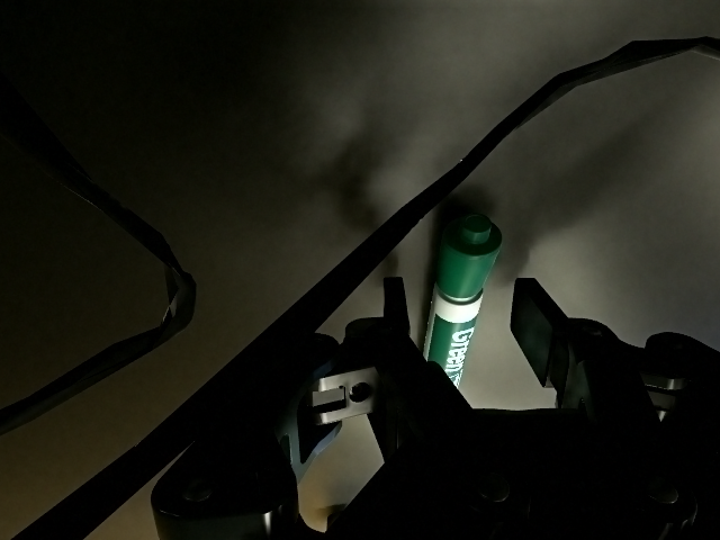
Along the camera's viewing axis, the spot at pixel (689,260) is 168 mm out.
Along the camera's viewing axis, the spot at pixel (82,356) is 221 mm out.
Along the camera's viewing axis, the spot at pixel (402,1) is 104 mm out.
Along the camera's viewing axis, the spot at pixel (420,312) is 193 mm out.
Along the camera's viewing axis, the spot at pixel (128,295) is 185 mm out.
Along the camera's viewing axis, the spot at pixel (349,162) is 137 mm out.
